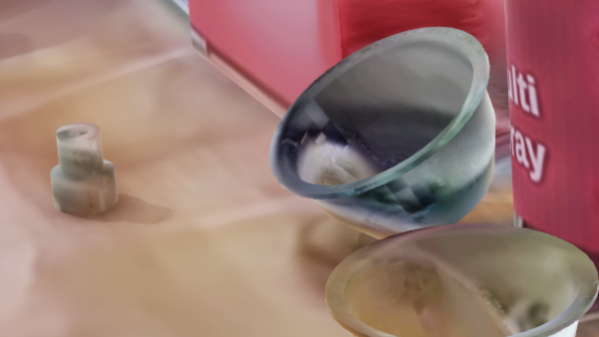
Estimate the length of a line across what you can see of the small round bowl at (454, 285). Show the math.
Real size ≈ 7.0 cm
Edge pixels: (334, 320), (577, 320)
Size in pixels = 577 - 334 = 243 px
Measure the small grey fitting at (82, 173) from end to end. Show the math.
Real size ≈ 3.2 cm
Edge pixels: (76, 122), (87, 214)
Size in pixels = √((87 - 76)² + (214 - 122)²) = 93 px
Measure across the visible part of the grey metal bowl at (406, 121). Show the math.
Real size ≈ 7.7 cm
Edge pixels: (269, 160), (494, 114)
Size in pixels = √((494 - 269)² + (160 - 114)²) = 230 px
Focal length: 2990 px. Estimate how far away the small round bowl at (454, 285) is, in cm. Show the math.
Depth = focal length · real size / size in pixels = 2990 · 7.0 / 243 = 86.1 cm
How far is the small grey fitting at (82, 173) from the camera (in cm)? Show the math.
Depth = focal length · real size / size in pixels = 2990 · 3.2 / 93 = 102.9 cm
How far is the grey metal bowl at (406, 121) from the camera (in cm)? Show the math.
Depth = focal length · real size / size in pixels = 2990 · 7.7 / 230 = 100.1 cm
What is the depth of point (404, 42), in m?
1.004
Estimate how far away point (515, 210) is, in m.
0.957
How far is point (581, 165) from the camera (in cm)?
92.8
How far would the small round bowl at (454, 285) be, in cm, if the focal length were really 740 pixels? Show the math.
Depth = focal length · real size / size in pixels = 740 · 7.0 / 243 = 21.3 cm
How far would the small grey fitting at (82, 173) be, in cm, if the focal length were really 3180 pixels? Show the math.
Depth = focal length · real size / size in pixels = 3180 · 3.2 / 93 = 109.4 cm
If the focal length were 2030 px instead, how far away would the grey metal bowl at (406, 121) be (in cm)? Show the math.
Depth = focal length · real size / size in pixels = 2030 · 7.7 / 230 = 68.0 cm
